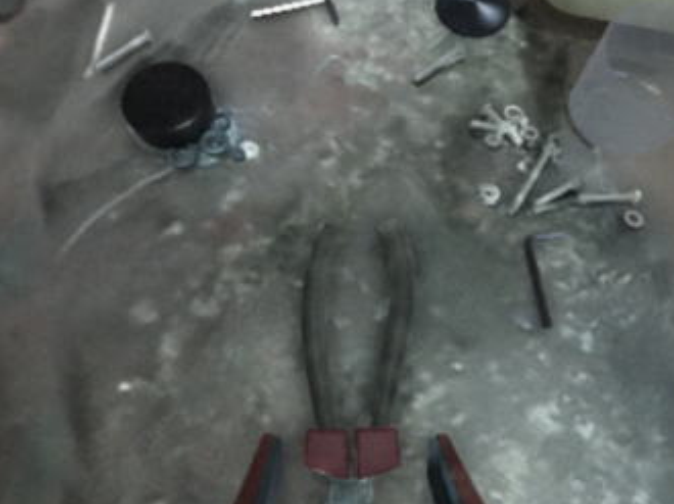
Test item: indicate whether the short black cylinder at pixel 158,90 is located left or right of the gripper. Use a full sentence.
Compared with the jaws, the short black cylinder at pixel 158,90 is off to the left.

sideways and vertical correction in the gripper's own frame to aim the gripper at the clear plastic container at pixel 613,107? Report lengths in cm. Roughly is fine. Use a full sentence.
The in-plane displacement from the gripper axis to the clear plastic container at pixel 613,107 amounts to 13 cm right and 14 cm up.

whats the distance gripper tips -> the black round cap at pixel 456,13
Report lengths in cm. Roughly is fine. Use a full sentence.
Right now, the black round cap at pixel 456,13 is 26 cm from the gripper tips.

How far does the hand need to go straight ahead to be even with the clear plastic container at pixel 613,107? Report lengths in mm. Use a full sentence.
Counting only the direction the gripper points, the clear plastic container at pixel 613,107 is ahead of the jaw tips by 73 mm.

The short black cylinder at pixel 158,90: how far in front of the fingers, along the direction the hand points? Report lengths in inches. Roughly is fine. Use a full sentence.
Counting only the direction the gripper points, the short black cylinder at pixel 158,90 is ahead of the jaw tips by 4 in.

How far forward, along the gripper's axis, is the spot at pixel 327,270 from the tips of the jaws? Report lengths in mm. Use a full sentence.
Depth-wise, along the approach, the spot at pixel 327,270 lies in front of the fingers by 48 mm.

